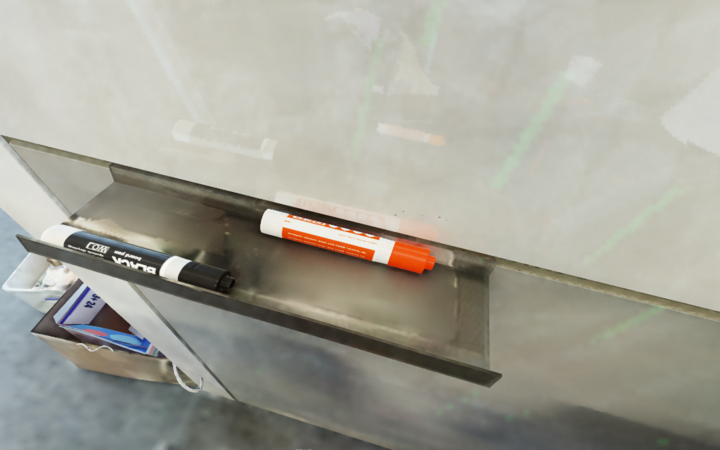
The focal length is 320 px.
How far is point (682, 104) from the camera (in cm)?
12.5
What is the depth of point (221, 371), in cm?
70.0
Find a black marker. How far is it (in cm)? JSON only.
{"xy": [136, 255], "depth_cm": 19.3}
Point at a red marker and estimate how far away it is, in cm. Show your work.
Pixel: (337, 241)
Endpoints: (261, 219), (391, 253)
Apparent size = sqrt((391 - 261)^2 + (253 - 219)^2) = 134 px
Real size: about 9.2 cm
Distance from the camera = focal length * real size / apparent size = 320 * 9.2 / 134 = 22.0 cm
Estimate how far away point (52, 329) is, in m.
0.839
